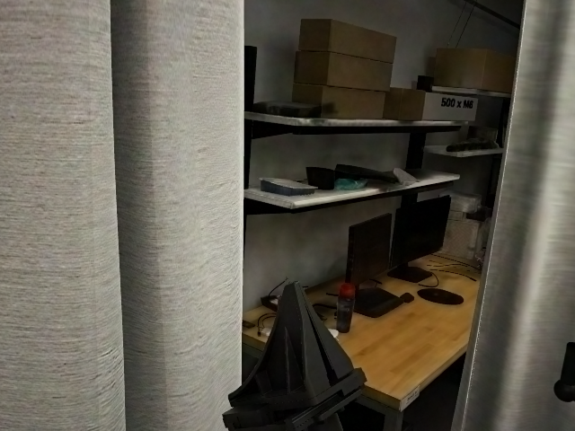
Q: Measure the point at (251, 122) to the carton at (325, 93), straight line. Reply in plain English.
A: Around 0.33 meters.
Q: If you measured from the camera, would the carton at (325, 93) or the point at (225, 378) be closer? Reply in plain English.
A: The point at (225, 378).
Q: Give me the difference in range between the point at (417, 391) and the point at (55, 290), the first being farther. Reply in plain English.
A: Something like 1.64 meters.
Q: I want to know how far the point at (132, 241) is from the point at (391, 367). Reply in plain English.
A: Just about 1.82 meters.
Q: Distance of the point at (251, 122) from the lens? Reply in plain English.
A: Roughly 2.36 meters from the viewpoint.
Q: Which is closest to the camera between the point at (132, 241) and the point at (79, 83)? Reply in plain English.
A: Looks like the point at (79, 83).
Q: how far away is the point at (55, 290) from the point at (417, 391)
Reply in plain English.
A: Around 1.88 meters.
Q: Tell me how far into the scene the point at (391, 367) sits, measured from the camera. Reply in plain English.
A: 2.26 meters from the camera.
